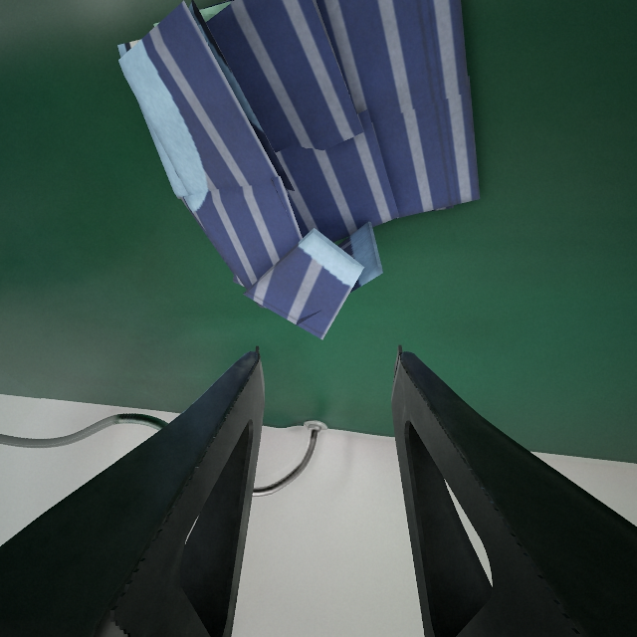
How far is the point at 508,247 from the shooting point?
0.926ft

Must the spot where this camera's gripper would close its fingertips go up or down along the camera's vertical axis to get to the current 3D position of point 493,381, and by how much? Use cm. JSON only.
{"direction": "down", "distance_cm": 5.8}

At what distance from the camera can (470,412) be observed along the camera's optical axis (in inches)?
2.67

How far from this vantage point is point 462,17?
0.183 m

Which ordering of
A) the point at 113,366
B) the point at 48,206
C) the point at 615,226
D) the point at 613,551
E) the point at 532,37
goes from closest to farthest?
the point at 613,551 < the point at 532,37 < the point at 615,226 < the point at 48,206 < the point at 113,366

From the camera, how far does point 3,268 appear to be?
17.03 inches

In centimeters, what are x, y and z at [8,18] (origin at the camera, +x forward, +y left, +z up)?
(22.9, 19.7, 19.1)

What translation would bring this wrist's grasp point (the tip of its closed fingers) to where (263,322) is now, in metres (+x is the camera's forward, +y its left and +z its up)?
(0.311, 0.066, 0.009)

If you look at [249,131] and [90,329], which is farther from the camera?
[90,329]

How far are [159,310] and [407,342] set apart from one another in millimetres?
293

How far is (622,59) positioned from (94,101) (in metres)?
0.327

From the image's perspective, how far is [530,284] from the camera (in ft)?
0.997

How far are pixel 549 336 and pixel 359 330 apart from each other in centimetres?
18.2

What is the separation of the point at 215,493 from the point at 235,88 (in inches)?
6.46

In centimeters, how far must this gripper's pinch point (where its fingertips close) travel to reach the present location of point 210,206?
15.4

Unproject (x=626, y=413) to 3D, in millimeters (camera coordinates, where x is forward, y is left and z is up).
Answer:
(410, -350, -108)

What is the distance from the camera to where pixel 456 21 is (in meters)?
0.183

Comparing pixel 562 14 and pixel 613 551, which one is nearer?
pixel 613 551

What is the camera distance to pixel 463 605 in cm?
7.3

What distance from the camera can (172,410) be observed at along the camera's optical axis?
0.661 metres

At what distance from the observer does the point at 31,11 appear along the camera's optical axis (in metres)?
0.224

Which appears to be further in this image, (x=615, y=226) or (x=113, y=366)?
(x=113, y=366)

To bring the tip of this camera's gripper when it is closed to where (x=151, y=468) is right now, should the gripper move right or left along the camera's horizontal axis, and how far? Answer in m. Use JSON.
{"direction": "left", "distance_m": 0.027}

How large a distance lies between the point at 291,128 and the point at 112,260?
0.265 metres

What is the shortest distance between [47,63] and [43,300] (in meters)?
0.319

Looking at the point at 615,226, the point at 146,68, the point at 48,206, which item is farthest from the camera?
the point at 48,206

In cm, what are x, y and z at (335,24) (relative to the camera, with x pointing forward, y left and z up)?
(19.3, -0.9, 15.7)
